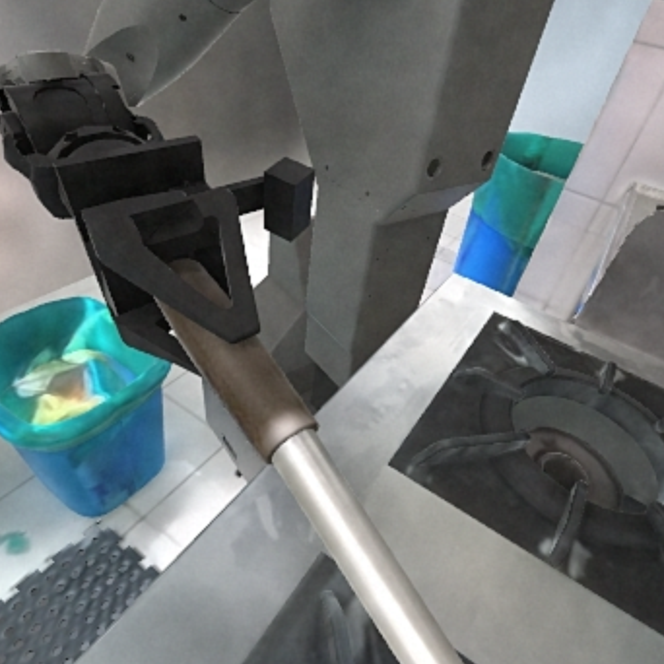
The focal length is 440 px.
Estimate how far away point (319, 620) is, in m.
0.289
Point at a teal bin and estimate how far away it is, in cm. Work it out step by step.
Location: (55, 348)
Edges: (3, 320), (157, 473)
Size in pixels = sqrt((157 - 3)^2 + (473 - 320)^2) = 217 px
True size ≈ 49.5 cm
Distance = focal length * true size / size in pixels = 440 * 49.5 / 217 = 100.4 cm
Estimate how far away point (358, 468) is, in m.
0.380
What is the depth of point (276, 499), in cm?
34.8
